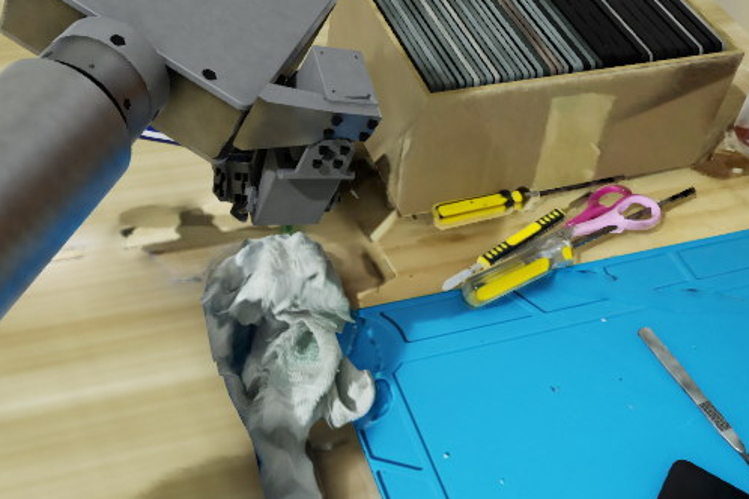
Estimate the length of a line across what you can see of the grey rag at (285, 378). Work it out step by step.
Physical size ≈ 6.6 cm
Edges: (230, 399), (346, 357)
Size in the image = √((346 − 230)² + (399 − 357)²) = 123 px
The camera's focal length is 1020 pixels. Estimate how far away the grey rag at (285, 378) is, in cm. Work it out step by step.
Distance from the camera = focal length × physical size ÷ size in the image = 1020 × 6.6 ÷ 123 = 54.7 cm
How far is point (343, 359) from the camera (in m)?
0.549
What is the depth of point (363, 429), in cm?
55.4
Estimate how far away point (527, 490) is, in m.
0.537
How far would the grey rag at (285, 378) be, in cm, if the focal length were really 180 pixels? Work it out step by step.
Distance from the camera = focal length × physical size ÷ size in the image = 180 × 6.6 ÷ 123 = 9.7 cm
